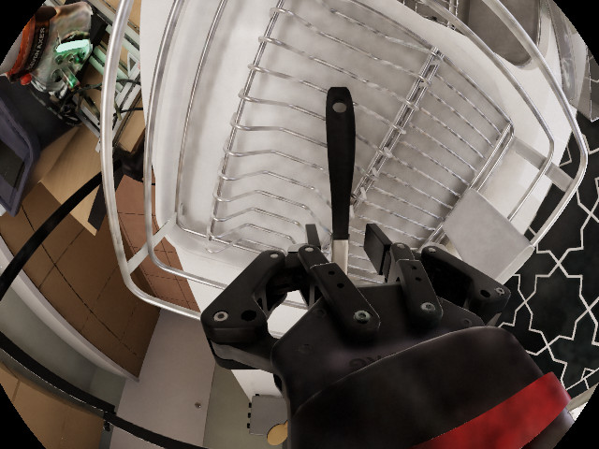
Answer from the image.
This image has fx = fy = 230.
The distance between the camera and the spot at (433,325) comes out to 0.065 m.
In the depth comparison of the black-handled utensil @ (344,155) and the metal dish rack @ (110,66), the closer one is the metal dish rack.
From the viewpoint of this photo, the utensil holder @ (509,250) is 0.153 m away.
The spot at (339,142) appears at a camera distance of 0.175 m.
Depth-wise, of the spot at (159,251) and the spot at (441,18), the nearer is the spot at (441,18).
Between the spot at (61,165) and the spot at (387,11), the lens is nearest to the spot at (387,11).
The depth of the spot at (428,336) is 0.065 m.
